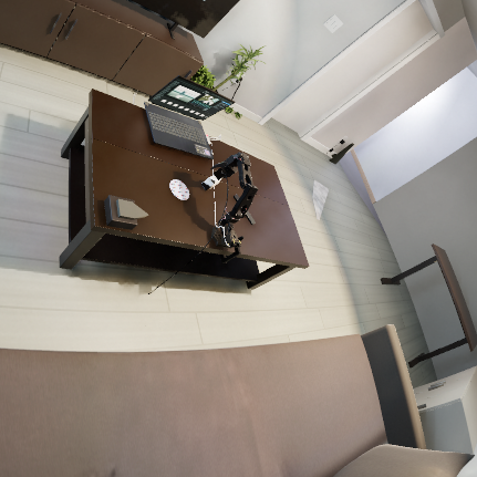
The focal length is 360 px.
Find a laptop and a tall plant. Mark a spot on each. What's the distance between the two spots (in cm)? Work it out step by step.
Laptop: pixel (164, 134), depth ≈ 158.5 cm
Tall plant: pixel (241, 68), depth ≈ 260.7 cm
Offset in the image plane ≈ 96.6 cm
Depth offset = 260.7 − 158.5 = 102.2 cm
Distance = √(offset in the image plane² + depth offset²) = √(96.6² + 102.2²) = 140.6 cm
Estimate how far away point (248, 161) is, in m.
1.446
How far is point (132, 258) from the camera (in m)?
1.568
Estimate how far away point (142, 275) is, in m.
1.674
